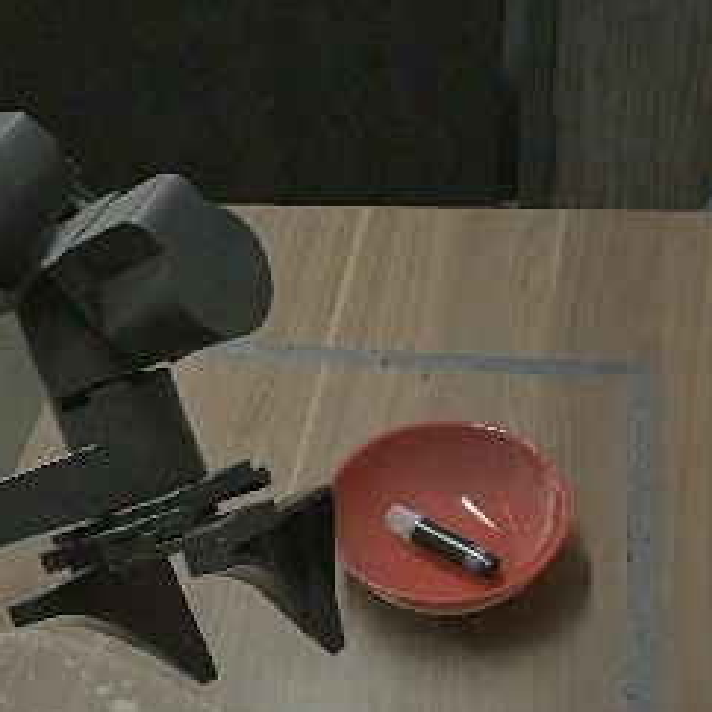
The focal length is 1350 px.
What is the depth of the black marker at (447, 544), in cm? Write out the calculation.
True span ≈ 6.3 cm
Edges: (415, 527), (496, 571)
Apparent span = √((496 − 415)² + (571 − 527)²) = 92 px
Depth = focal length × true span ÷ apparent span = 1350 × 6.3 ÷ 92 = 92.4 cm
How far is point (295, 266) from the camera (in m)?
1.171
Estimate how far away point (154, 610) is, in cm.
66.0
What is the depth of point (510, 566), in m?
0.902
